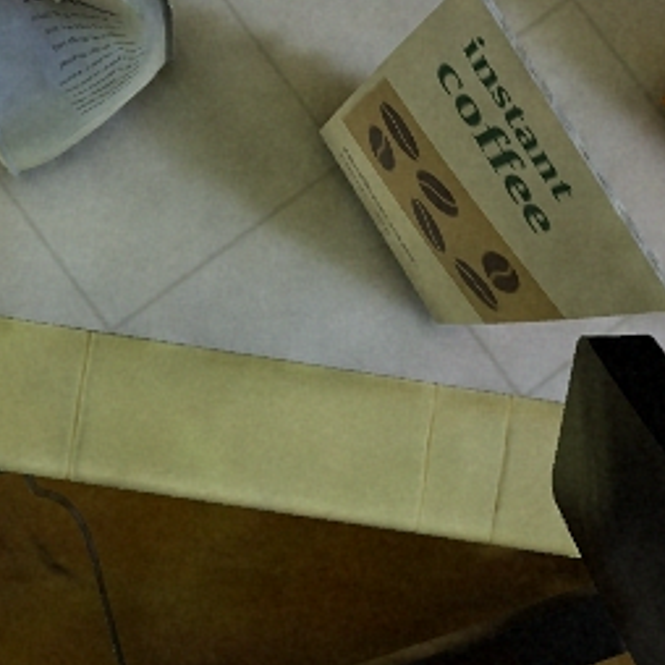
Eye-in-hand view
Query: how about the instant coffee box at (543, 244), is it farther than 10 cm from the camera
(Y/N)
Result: Y
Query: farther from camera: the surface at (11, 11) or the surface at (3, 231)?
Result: surface at (3, 231)
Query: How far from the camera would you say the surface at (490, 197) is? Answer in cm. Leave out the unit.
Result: 25.6
